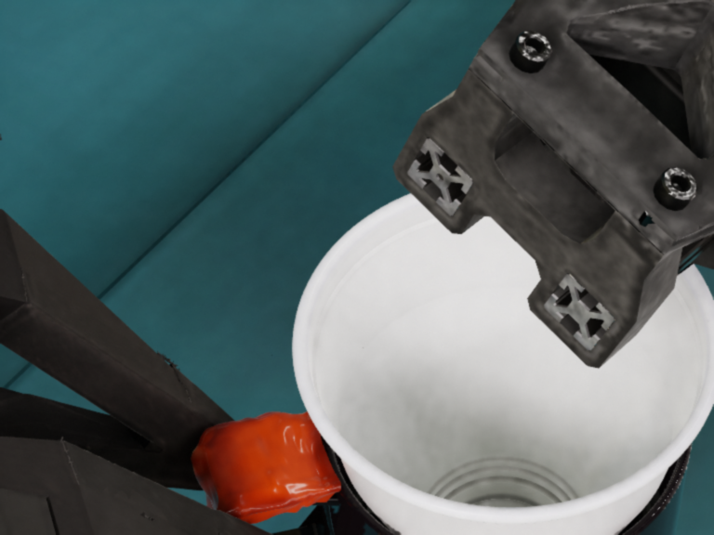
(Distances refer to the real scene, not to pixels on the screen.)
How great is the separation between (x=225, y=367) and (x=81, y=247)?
0.073 metres

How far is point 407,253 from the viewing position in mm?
431

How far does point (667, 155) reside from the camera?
308 millimetres

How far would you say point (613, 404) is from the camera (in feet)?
1.457

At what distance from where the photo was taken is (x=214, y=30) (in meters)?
0.761

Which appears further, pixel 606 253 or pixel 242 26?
pixel 242 26

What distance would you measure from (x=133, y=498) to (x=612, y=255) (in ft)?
0.350

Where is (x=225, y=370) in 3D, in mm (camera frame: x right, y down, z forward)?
(-41, 32, 664)

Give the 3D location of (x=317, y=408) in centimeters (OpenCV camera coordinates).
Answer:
(-0.7, 2.6, 39.3)

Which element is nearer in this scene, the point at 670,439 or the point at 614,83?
the point at 614,83

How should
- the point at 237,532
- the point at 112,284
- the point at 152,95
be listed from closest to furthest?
the point at 237,532 → the point at 112,284 → the point at 152,95

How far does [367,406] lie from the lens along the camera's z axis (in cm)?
43.9

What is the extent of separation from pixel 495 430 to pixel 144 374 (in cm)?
9.1

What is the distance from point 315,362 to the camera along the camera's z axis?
409mm

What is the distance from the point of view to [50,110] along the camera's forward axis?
0.744 metres

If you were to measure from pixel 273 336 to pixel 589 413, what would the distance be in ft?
0.762

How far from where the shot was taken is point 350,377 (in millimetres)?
432

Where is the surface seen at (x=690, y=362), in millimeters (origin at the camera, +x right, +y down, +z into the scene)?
(64, 18, 411)

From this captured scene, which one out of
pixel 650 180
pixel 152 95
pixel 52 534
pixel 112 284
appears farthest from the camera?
pixel 152 95

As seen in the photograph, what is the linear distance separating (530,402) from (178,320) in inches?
9.43

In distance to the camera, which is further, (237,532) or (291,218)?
(291,218)

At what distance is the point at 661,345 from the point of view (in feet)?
1.396

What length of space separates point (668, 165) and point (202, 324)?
0.382 metres
